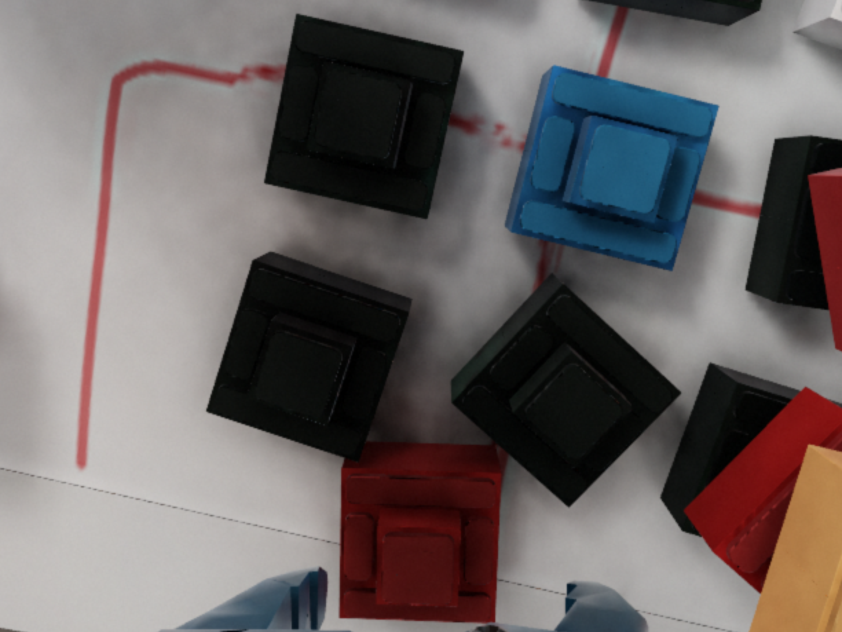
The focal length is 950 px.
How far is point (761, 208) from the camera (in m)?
0.198
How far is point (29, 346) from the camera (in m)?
0.206
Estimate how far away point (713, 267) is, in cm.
20.1
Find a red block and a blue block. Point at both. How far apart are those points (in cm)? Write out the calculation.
Red block: pixel (420, 497), depth ≈ 18.7 cm
Blue block: pixel (611, 150), depth ≈ 16.7 cm
Offset in the image plane ≈ 7.3 cm
Depth offset = 18.7 - 16.7 = 2.0 cm
Distance = √(offset in the image plane² + depth offset²) = √(7.3² + 2.0²) = 7.6 cm
